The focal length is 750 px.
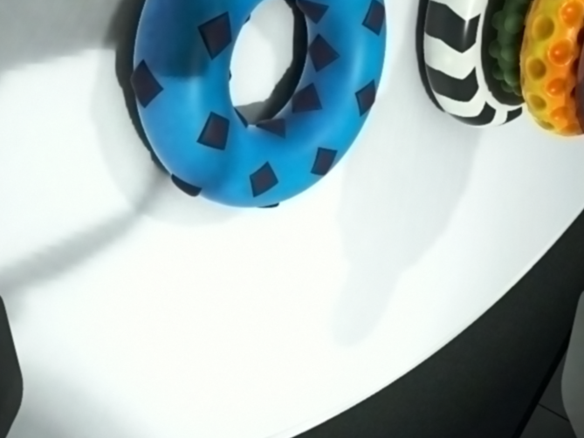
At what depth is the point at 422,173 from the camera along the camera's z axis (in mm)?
350

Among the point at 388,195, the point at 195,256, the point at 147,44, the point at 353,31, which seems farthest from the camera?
the point at 388,195

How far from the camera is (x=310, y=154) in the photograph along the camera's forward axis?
0.247 m

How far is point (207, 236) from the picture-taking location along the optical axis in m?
0.265

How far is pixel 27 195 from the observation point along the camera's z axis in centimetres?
21.0

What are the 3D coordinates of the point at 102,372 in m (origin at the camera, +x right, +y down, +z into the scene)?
(-0.063, 0.052, 0.253)

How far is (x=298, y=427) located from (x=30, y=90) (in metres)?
0.213

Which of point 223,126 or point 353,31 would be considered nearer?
point 223,126

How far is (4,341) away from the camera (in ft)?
0.367

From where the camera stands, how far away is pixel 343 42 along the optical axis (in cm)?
24.6

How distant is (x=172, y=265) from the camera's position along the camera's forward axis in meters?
0.258

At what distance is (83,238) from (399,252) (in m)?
0.175

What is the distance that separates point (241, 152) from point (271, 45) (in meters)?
0.050

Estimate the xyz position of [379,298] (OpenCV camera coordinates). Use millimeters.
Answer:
(42, 38, 362)

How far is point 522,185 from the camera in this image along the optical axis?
1.409 feet

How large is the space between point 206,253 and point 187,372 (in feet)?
0.159

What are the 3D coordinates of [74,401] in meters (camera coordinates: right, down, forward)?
(-0.071, 0.060, 0.249)

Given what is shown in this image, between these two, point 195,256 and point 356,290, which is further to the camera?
point 356,290

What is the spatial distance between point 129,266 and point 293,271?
82 millimetres

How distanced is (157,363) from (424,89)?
0.162 m

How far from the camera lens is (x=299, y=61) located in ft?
0.876

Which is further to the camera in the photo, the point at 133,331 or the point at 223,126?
the point at 133,331

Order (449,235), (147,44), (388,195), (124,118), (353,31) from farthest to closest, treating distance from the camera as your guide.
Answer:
(449,235) > (388,195) > (353,31) > (124,118) > (147,44)
